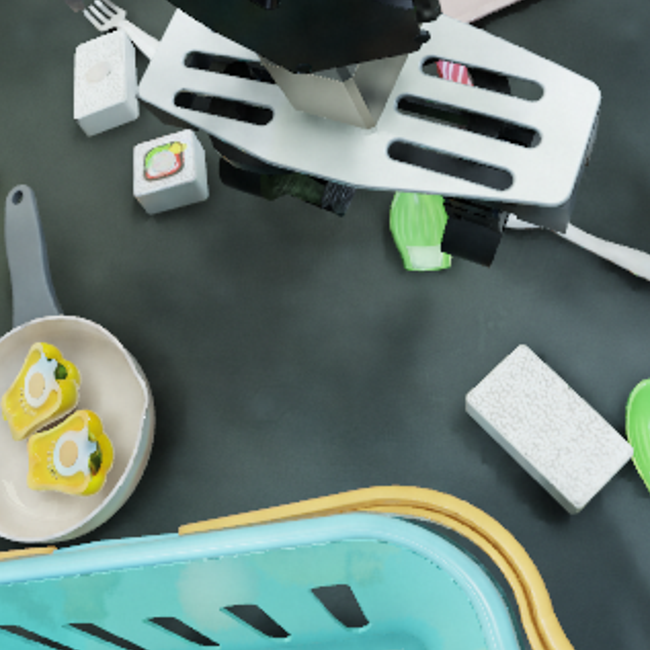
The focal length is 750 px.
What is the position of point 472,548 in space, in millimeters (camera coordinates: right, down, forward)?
(66, 99, 316)

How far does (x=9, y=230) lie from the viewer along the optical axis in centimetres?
39.6

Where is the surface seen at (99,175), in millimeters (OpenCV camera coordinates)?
(-141, -94, 446)

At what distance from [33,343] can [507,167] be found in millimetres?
286

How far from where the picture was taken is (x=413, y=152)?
22.8cm

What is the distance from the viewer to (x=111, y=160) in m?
0.448

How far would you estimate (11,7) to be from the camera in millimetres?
547

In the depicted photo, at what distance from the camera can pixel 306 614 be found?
0.875 feet

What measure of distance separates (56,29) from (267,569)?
465 millimetres

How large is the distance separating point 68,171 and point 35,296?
110 millimetres

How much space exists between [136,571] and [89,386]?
0.189m

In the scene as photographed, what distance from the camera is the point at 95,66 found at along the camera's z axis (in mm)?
457

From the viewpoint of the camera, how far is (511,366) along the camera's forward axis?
32.3 centimetres

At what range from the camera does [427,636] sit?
281 mm

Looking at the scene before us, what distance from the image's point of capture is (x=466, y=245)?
246mm

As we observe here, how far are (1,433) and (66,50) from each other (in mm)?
289

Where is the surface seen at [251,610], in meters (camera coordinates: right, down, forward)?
(-0.035, 0.131, 0.325)
